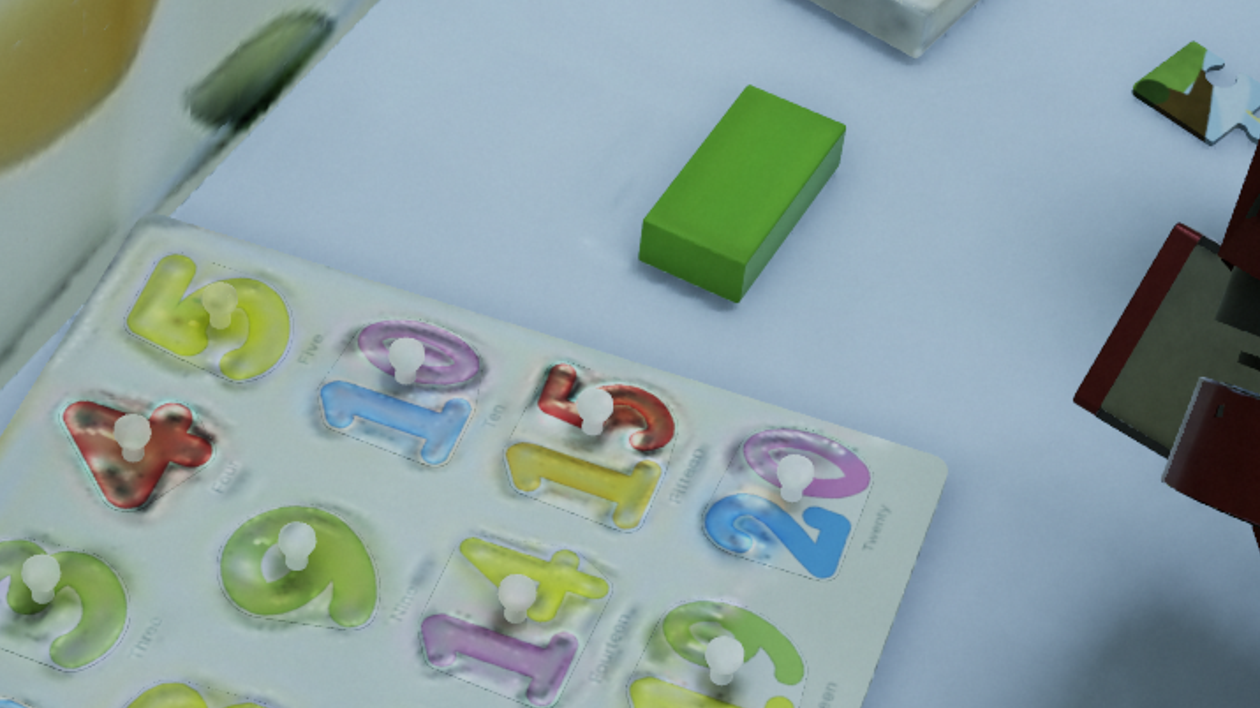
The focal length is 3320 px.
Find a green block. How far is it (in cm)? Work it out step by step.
Pixel: (748, 178)
Edges: (692, 156), (792, 229)
Apparent size = √((792 − 692)² + (229 − 156)²) = 124 px
Actual size ≈ 3.2 cm
Distance from the camera = focal length × actual size ÷ apparent size = 3320 × 3.2 ÷ 124 = 85.7 cm
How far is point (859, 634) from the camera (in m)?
0.768
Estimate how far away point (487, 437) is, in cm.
80.1
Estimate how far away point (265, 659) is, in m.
0.754
